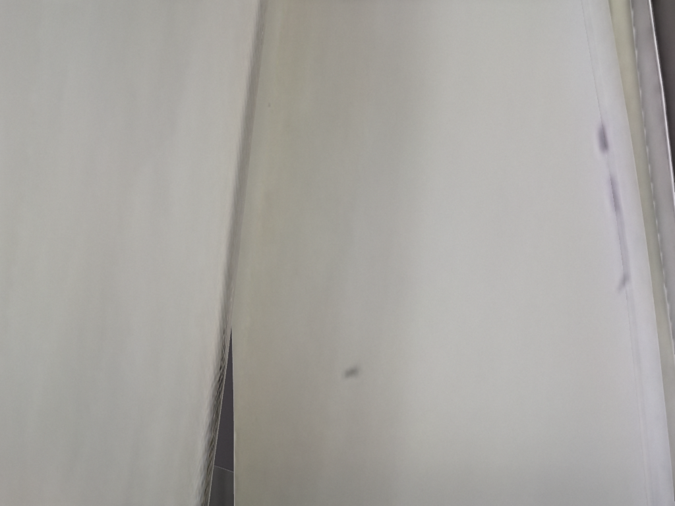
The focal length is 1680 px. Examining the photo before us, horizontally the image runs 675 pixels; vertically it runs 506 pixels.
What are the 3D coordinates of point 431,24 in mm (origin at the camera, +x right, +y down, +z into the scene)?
(29, -70, 518)

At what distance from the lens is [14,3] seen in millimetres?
399

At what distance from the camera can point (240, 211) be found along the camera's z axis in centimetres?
50.1

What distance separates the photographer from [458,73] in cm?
50.9

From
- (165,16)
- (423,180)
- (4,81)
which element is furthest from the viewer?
(423,180)

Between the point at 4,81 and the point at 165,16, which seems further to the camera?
the point at 165,16

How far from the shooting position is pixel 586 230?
0.471 metres

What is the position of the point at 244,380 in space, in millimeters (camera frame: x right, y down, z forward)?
(-33, 46, 601)

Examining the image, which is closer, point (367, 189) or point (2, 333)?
point (2, 333)

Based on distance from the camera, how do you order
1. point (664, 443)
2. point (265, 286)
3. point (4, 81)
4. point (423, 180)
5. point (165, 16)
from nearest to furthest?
point (4, 81) < point (165, 16) < point (664, 443) < point (423, 180) < point (265, 286)

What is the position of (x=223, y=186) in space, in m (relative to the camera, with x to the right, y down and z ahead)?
(-0.032, -0.019, 0.474)

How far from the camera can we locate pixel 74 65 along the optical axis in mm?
412

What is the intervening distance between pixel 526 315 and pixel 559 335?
1.4 cm

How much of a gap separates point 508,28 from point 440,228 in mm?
67

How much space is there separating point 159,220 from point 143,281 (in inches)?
0.66

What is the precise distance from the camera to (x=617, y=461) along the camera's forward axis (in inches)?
18.31

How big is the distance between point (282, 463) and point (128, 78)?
0.656 ft

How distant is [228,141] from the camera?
1.549ft

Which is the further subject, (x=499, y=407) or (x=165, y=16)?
(x=499, y=407)

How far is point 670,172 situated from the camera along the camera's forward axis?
47.2 cm

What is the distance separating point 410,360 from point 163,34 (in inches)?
5.92

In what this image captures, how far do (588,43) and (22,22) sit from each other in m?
0.159

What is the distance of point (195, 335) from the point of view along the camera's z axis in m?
0.472
